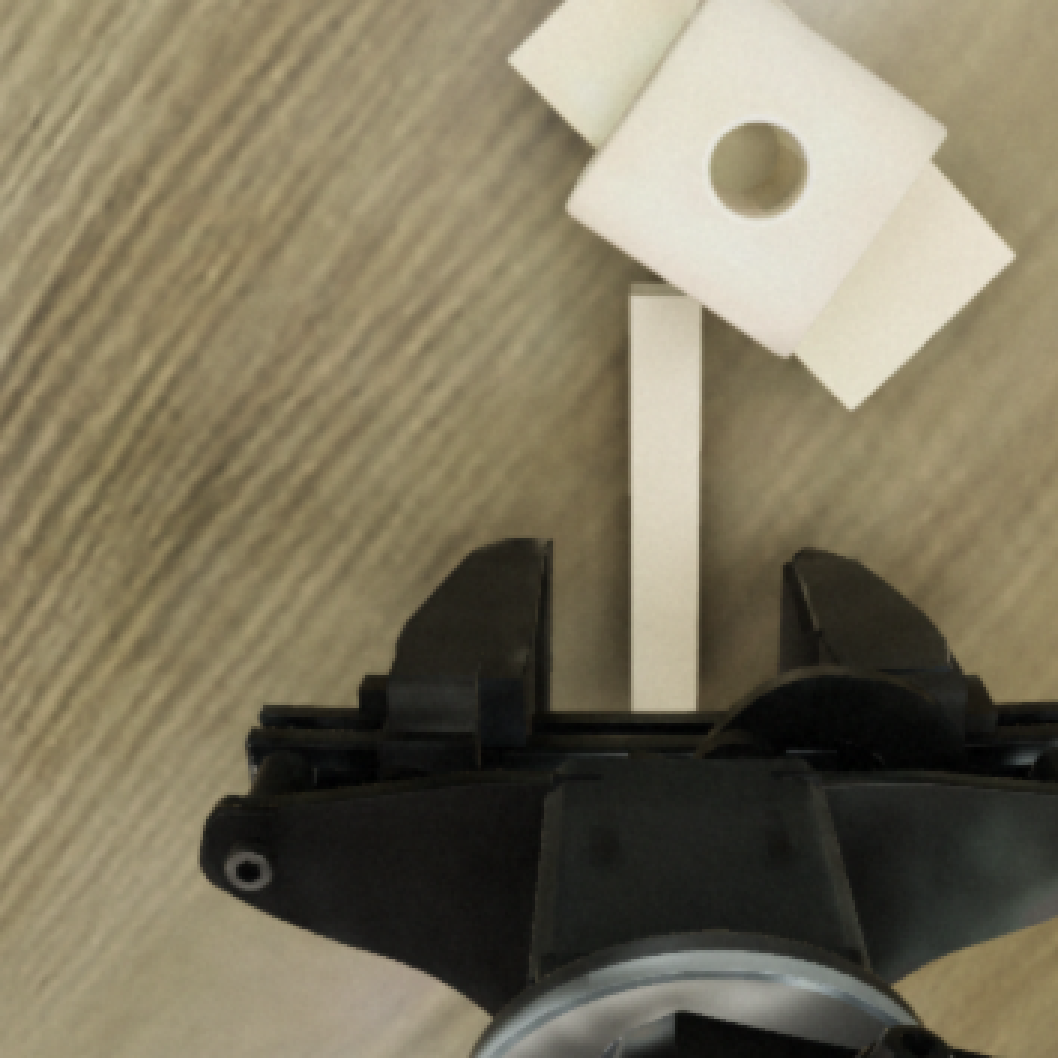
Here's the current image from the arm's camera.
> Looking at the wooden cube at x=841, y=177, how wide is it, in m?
approximately 0.029 m
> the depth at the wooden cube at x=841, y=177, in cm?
approximately 14.4 cm
